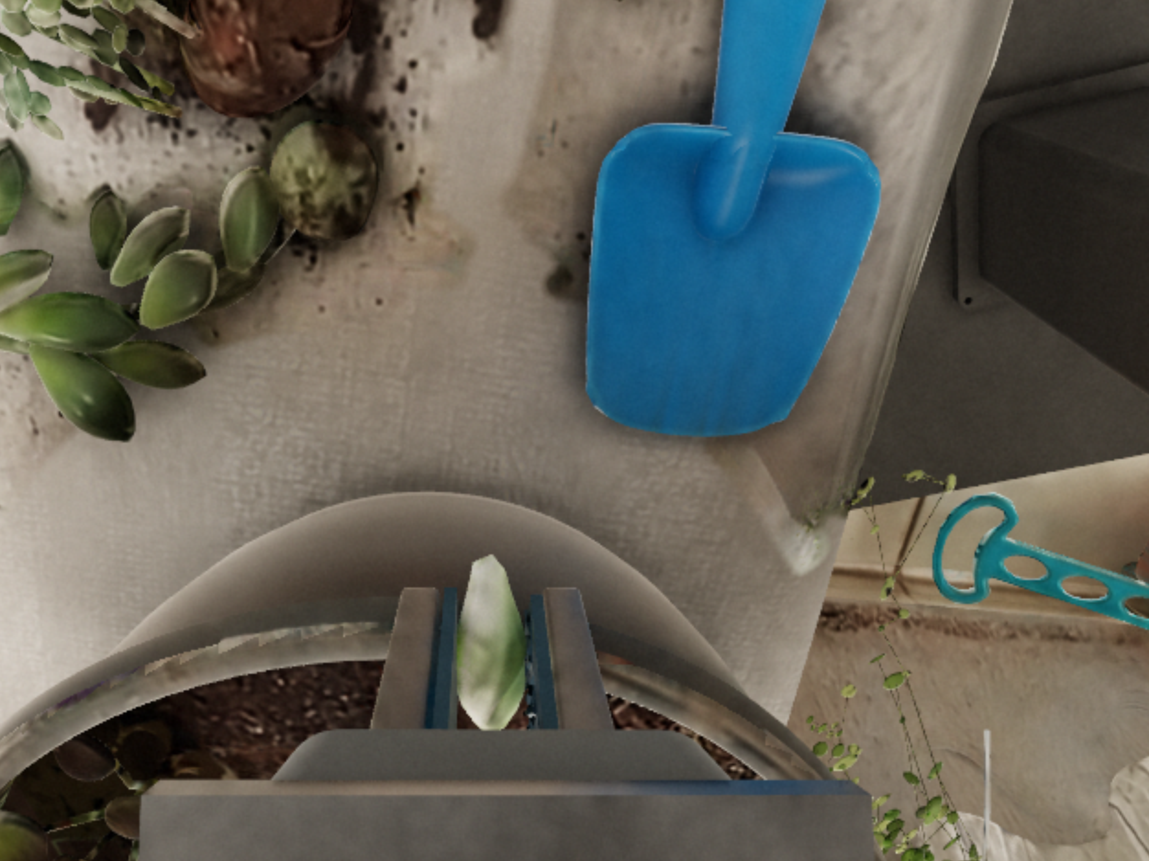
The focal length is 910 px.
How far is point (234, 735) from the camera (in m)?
0.223
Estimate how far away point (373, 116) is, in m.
0.243
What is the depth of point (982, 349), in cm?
82.3
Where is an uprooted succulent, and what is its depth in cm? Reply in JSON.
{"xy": [272, 13], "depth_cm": 20.7}
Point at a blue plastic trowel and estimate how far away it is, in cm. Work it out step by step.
Pixel: (720, 239)
Edge pixels: (615, 146), (875, 166)
Span in pixels = √((875 - 615)² + (166 - 146)²) = 261 px
Real span ≈ 6.7 cm
Depth = focal length × real span / span in pixels = 910 × 6.7 / 261 = 23.4 cm
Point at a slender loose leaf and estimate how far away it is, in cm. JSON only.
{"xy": [490, 650], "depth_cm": 14.2}
